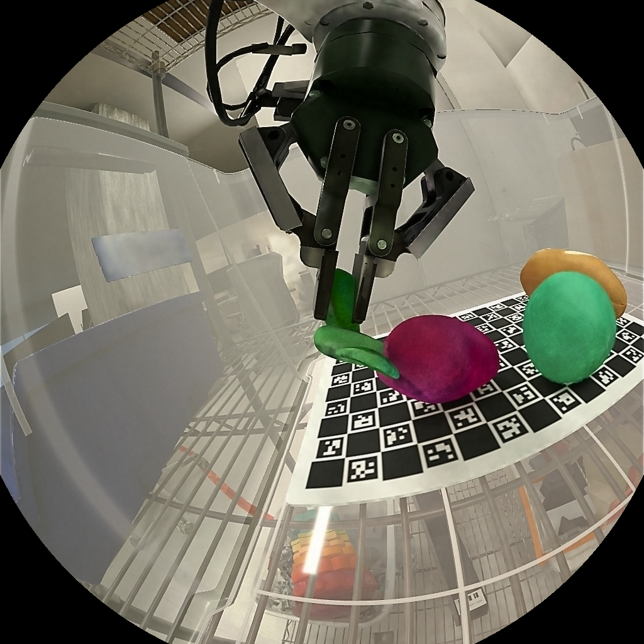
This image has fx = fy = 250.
What's the camera depth reading for point 265,166? No need to be exact.
=> 10 centimetres from the camera.
Work out how far point 354,378 is from the camera's viewpoint. No need to be exact.
=> About 20 centimetres.
Compute the depth of the green egg-shaped toy located at 553,318 in camera coordinates. No need to be exact.
=> Maybe 8 centimetres.
which one closer to camera, point 378,109 or point 280,107?
=> It looks like point 378,109 is nearer.
depth from camera for the pink radish toy located at 408,353
No need to be exact.
=> The depth is 11 centimetres.
does point 441,475 exceed 3.9 centimetres in distance from the camera
=> Yep
